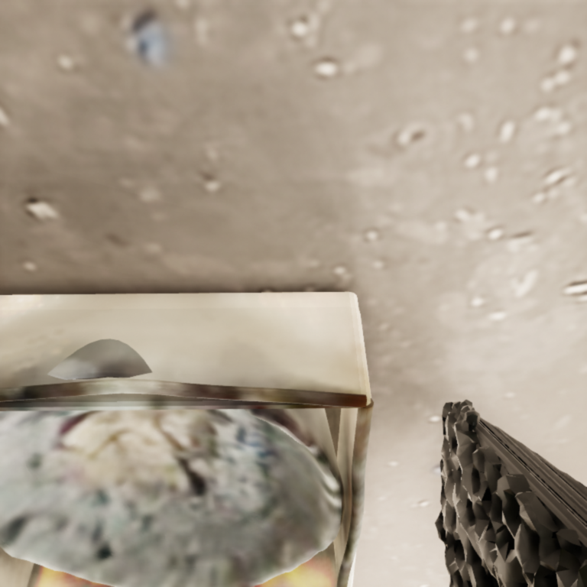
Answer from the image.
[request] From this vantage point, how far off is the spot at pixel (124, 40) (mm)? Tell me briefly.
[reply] Estimated at 61 mm.
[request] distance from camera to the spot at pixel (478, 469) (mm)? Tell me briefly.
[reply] 76 mm or so.
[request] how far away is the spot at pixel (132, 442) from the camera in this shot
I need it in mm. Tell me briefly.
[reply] 95 mm, roughly.
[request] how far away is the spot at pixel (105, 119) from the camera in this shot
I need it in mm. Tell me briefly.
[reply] Looks like 66 mm.
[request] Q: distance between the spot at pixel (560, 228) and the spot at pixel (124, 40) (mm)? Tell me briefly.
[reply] approx 52 mm
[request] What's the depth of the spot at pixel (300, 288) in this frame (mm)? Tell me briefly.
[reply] It's 81 mm away.
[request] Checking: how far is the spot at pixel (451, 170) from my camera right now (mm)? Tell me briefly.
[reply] 70 mm, roughly.
